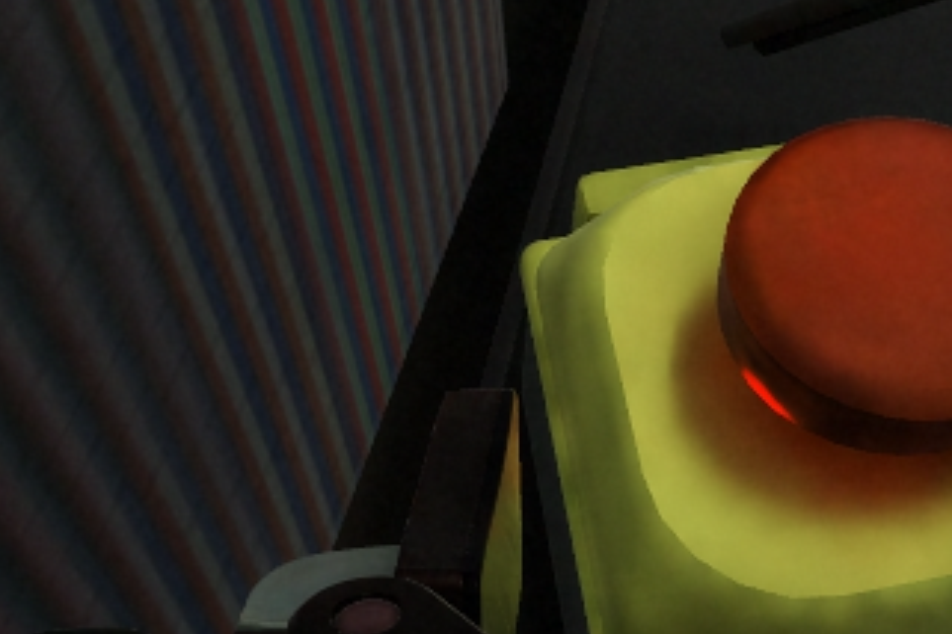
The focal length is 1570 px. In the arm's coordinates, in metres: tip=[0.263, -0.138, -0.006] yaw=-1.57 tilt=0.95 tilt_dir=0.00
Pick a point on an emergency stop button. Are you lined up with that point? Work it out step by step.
Emergency stop button: at (894, 552)
Spot straight below the gripper: (863, 524)
Error right in the picture ≈ 0.003 m
Error up in the picture ≈ -0.003 m
Picture right, in the arm's axes = (cos(yaw), sin(yaw)) = (cos(-1.57), sin(-1.57)) = (0.001, -1.000)
Picture up, in the arm's axes = (-sin(yaw), cos(yaw)) = (1.000, 0.001)
Move = error right × picture right + error up × picture up = 0.003 × (0.001, -1.000) + (-0.003) × (1.000, 0.001) = (-0.003, -0.003) m
New position = tip + move = (0.263, -0.138) + (-0.003, -0.003) = (0.260, -0.141) m
Length of the move = √((-0.003)² + (-0.003)²) = 0.004 m
Lined up (within 0.02 m)? 0.004 < 0.02, so yes
